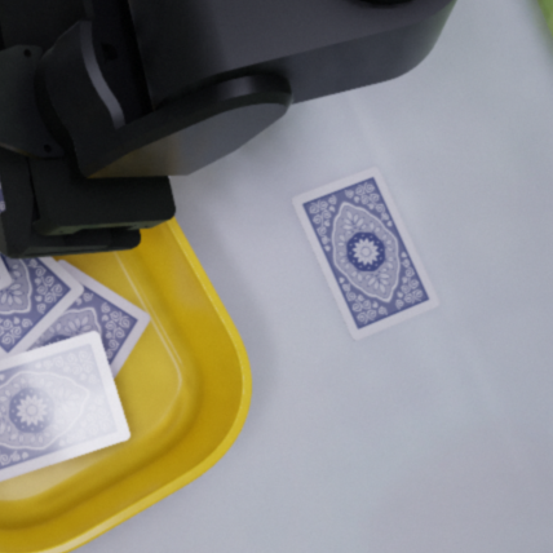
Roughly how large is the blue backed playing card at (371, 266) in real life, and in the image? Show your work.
Real size ≈ 8.7 cm
Opposite edges: (334, 181), (397, 324)
Apparent size = √((397 - 334)² + (324 - 181)²) = 156 px
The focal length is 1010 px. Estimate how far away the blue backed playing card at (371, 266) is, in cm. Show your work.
Depth = focal length · real size / apparent size = 1010 · 8.7 / 156 = 56.3 cm
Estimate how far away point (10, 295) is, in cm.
51.5
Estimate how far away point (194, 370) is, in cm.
52.4
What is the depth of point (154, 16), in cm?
33.8
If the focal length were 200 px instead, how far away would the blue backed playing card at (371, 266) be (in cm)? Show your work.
Depth = focal length · real size / apparent size = 200 · 8.7 / 156 = 11.2 cm
